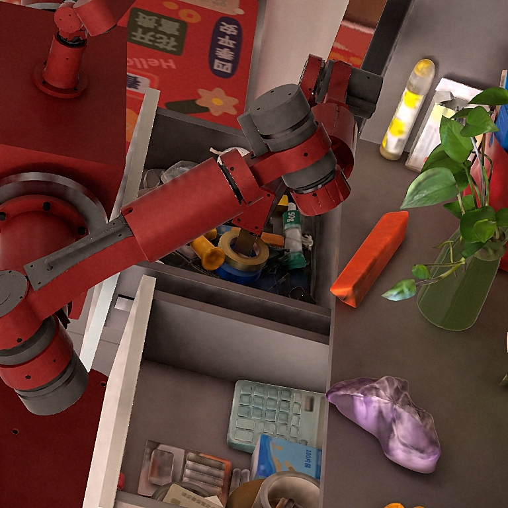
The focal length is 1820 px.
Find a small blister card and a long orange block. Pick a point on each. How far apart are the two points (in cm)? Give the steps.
Small blister card: at (153, 475), depth ≈ 224.0 cm
Long orange block: at (367, 274), depth ≈ 239.5 cm
Offset in the image plane ≈ 36.8 cm
Depth offset = 239.5 - 224.0 = 15.5 cm
Total distance = √(offset in the image plane² + depth offset²) = √(36.8² + 15.5²) = 39.9 cm
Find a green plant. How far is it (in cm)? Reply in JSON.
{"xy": [475, 249], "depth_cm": 226.9}
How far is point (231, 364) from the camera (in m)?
2.401
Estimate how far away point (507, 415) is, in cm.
232.3
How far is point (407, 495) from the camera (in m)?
2.169
